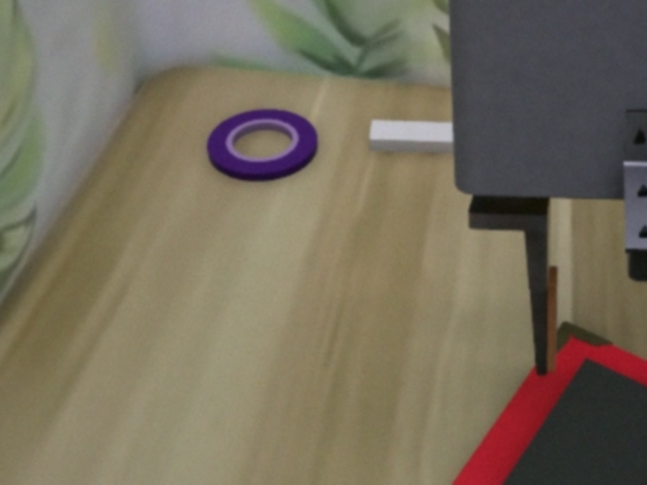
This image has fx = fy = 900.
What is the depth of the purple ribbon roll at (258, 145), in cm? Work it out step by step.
Physical size ≈ 7.1 cm
Opposite edges: (206, 145), (318, 145)
Size in pixels = 318 − 206 = 112 px
Distance = focal length × physical size / size in pixels = 900 × 7.1 / 112 = 57.1 cm
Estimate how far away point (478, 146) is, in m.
0.291
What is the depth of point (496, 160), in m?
0.291
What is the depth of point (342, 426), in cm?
41.2
